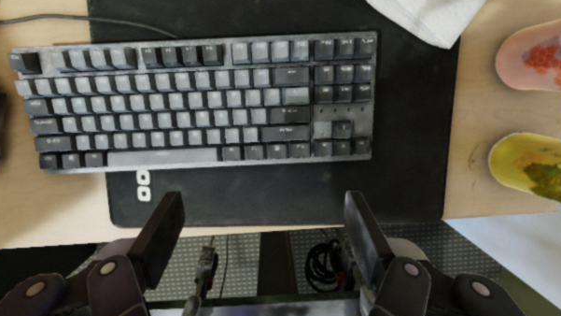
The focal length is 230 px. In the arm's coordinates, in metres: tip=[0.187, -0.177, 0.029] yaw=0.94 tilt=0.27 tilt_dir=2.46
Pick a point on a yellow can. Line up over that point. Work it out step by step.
Yellow can: pixel (554, 179)
Spot straight below the gripper: (266, 148)
Error right in the picture ~ 0.251 m
Error up in the picture ~ -0.018 m
Picture right, in the arm's axes = (cos(yaw), sin(yaw)) = (cos(0.94), sin(0.94)) = (0.590, 0.808)
Picture up, in the arm's axes = (-sin(yaw), cos(yaw)) = (-0.808, 0.590)
Move = error right * picture right + error up * picture up = 0.251 * (0.590, 0.808) + (-0.018) * (-0.808, 0.590) = (0.163, 0.192) m
Target = tip + move = (0.187, -0.177) + (0.163, 0.192) = (0.350, 0.015) m
Length of the move = sqrt(0.163**2 + 0.192**2) = 0.252 m
Lined up to begin with (within 0.02 m)? 0.252 >= 0.02, so no
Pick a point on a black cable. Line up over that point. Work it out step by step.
Black cable: pixel (21, 19)
Spot straight below the gripper: (266, 148)
Error right in the picture ~ -0.260 m
Error up in the picture ~ 0.137 m
Picture right, in the arm's axes = (cos(yaw), sin(yaw)) = (cos(0.94), sin(0.94)) = (0.590, 0.808)
Picture up, in the arm's axes = (-sin(yaw), cos(yaw)) = (-0.808, 0.590)
Move = error right * picture right + error up * picture up = -0.260 * (0.590, 0.808) + 0.137 * (-0.808, 0.590) = (-0.264, -0.129) m
Target = tip + move = (0.187, -0.177) + (-0.264, -0.129) = (-0.077, -0.306) m
Length of the move = sqrt((-0.264)**2 + (-0.129)**2) = 0.294 m
Lined up to begin with (within 0.02 m)? 0.294 >= 0.02, so no
